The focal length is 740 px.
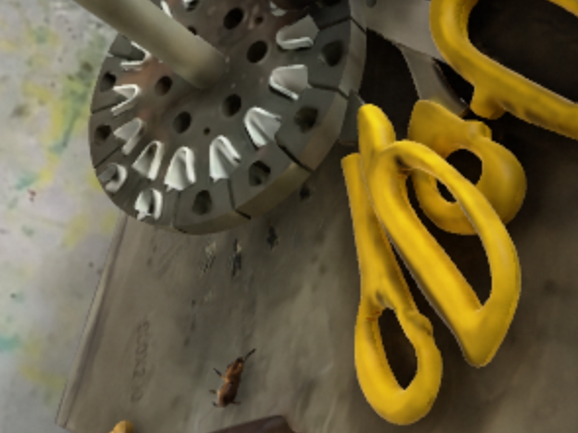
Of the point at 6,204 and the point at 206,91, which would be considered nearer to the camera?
the point at 206,91

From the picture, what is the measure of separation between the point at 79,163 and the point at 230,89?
0.213m

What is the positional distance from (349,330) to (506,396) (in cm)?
7.6

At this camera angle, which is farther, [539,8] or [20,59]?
[20,59]

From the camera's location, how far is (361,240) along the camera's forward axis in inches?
9.72

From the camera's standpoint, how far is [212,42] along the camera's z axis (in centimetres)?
31.2

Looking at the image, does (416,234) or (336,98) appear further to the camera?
(336,98)

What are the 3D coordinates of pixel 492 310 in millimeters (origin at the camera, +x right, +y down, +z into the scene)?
(53, 24, 187)

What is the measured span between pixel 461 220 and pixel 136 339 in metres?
0.238

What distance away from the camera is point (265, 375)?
304 mm

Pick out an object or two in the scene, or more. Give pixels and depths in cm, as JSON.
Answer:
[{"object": "yellow scissors", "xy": [369, 136], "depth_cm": 25.0}, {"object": "slotted metal disc", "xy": [163, 93], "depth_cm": 32.7}]

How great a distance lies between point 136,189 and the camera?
311 millimetres

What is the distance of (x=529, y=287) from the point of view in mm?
206

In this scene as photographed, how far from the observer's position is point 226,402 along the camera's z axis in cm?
31.1

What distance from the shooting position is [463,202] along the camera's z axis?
20.1cm

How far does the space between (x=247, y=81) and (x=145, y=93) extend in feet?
0.181

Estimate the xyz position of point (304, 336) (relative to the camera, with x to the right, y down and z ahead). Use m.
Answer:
(0.007, 0.046, 0.289)

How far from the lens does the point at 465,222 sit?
215mm
